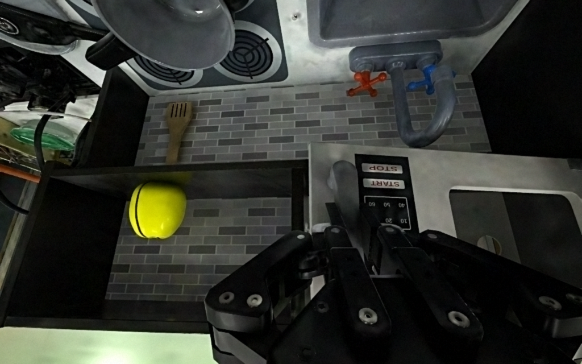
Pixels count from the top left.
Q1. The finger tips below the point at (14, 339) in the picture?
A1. No.

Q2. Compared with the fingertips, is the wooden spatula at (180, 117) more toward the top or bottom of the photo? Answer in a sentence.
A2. The wooden spatula at (180, 117) is closer to the top edge than the fingertips.

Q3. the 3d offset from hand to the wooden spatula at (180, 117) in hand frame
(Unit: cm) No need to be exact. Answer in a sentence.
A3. That's 25 cm to the left, 5 cm up and 29 cm forward.

